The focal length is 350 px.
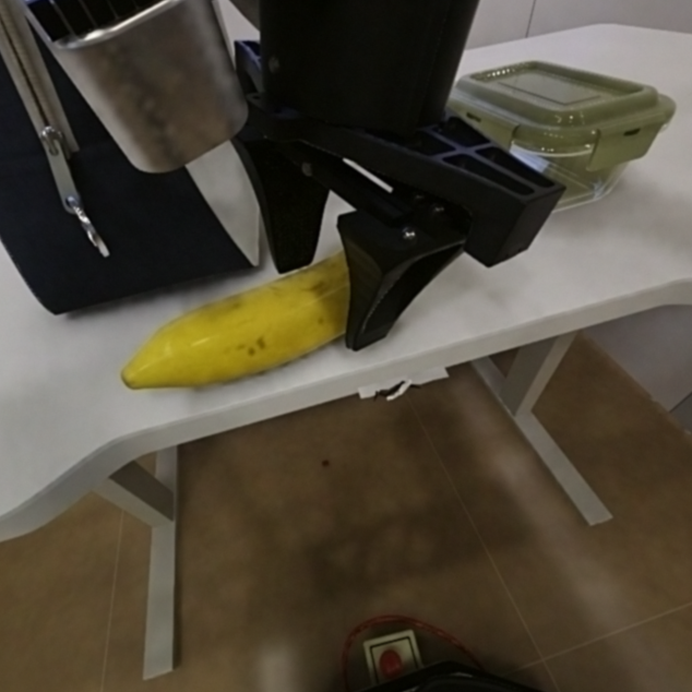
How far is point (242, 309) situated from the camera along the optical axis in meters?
0.154

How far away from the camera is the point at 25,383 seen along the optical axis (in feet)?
0.609

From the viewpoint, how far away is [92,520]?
2.860 ft

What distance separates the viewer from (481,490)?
873 millimetres

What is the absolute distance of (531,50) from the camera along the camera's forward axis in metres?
0.572

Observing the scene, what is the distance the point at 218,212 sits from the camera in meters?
0.208

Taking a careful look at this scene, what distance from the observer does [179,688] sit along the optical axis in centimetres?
65.0

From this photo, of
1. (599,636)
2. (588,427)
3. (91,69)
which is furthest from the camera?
(588,427)

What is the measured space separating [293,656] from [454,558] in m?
0.385

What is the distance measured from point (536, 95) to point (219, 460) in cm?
99.1

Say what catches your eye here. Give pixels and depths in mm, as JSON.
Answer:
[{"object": "yellow banana", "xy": [199, 353], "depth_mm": 144}]

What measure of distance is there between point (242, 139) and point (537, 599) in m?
0.934

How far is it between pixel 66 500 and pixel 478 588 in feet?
2.722

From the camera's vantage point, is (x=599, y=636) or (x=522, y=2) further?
(x=599, y=636)

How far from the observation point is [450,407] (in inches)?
40.73

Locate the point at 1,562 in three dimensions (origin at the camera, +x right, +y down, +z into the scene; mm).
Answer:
(-852, 536, 814)

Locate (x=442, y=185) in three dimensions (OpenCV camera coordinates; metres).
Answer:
(0.025, -0.042, 0.096)

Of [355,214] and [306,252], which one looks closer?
[355,214]
